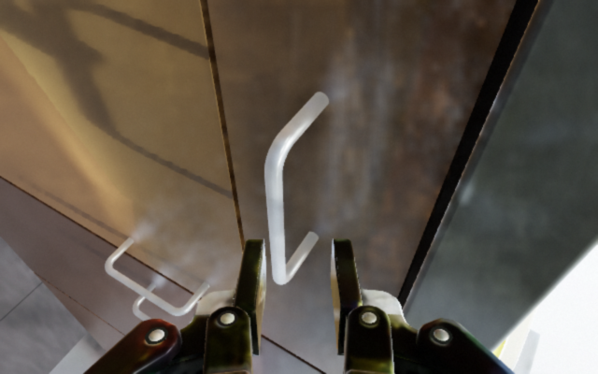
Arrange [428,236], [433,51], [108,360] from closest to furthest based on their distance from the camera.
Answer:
[108,360], [433,51], [428,236]

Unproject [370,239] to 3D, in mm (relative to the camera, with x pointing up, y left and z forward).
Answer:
(-26, -36, 216)

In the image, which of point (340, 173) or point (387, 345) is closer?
point (387, 345)

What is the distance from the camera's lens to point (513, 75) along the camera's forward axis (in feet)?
0.32

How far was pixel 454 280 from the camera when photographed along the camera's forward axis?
0.522ft

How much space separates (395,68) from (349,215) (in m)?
0.09

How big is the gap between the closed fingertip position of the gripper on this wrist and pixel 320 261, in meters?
0.09

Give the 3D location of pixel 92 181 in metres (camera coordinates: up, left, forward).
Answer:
(0.004, 0.179, 0.374)

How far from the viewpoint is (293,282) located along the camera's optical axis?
29.7 centimetres

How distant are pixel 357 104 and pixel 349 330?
84mm

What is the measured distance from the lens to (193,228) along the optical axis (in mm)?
326

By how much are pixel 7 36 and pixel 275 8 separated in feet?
0.71

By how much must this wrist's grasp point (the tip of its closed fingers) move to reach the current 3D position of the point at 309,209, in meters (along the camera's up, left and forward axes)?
(0.015, -0.006, 0.061)

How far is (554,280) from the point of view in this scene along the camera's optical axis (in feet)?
0.44

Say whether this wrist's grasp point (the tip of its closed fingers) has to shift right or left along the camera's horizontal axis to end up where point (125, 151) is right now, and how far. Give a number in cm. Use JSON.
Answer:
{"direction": "left", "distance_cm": 11.9}

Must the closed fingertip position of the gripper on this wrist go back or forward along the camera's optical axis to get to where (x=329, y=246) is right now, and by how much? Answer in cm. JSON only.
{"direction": "forward", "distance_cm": 7.5}

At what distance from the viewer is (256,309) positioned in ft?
0.43

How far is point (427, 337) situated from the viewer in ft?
0.37

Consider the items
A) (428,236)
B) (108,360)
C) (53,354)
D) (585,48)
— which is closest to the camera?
(585,48)

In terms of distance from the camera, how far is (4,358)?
3.790 ft

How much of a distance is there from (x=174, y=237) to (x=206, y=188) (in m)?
0.11

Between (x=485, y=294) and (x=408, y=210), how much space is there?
0.05 meters

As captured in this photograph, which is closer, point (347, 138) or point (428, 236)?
point (347, 138)

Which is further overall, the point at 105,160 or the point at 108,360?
the point at 105,160

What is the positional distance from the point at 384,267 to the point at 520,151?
0.13m

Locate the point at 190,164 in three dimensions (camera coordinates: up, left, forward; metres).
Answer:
(0.014, 0.066, 0.261)

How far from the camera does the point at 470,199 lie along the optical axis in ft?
0.42
